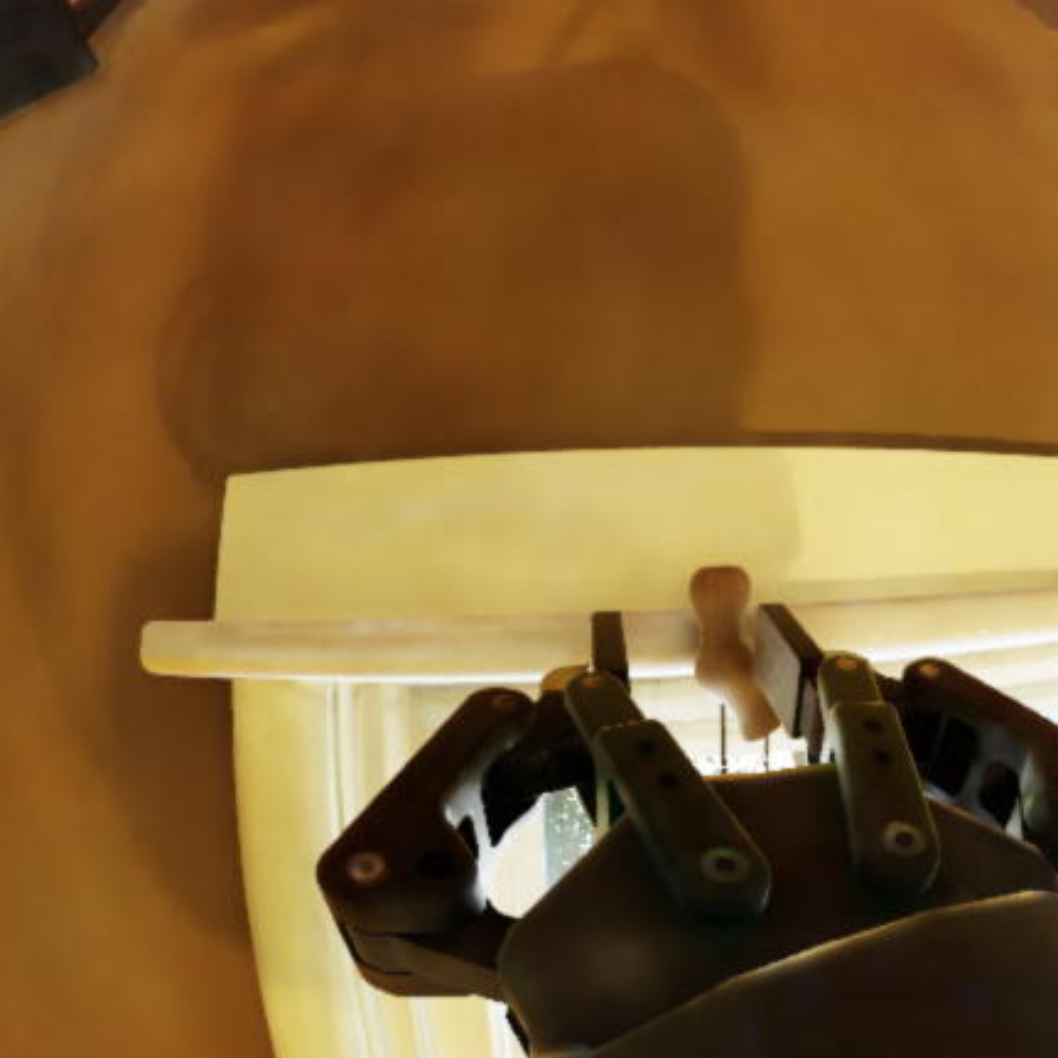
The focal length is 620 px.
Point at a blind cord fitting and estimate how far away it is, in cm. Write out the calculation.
Pixel: (713, 612)
Edge pixels: (692, 671), (753, 658)
Span in the image = √((753 - 692)² + (671 - 658)²) = 62 px
True span ≈ 1.8 cm
Depth = focal length · true span / span in the image = 620 · 1.8 / 62 = 18.0 cm
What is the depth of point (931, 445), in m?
0.245
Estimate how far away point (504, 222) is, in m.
0.265
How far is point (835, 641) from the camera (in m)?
0.192
